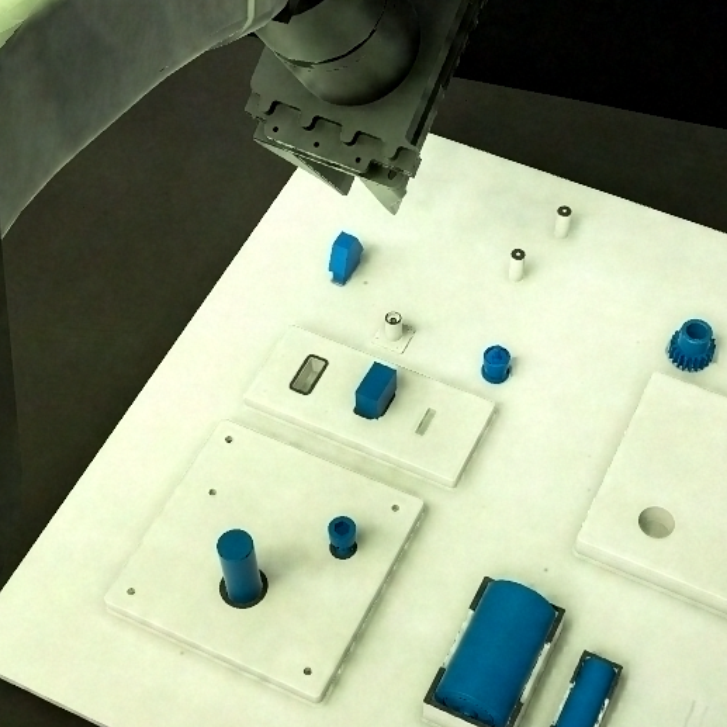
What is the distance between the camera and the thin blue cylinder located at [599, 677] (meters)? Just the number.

0.607

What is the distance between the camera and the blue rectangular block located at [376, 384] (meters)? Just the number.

0.687

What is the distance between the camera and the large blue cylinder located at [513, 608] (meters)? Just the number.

0.607

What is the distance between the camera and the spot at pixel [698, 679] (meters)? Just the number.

0.620

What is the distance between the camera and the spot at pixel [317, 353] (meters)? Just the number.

0.719

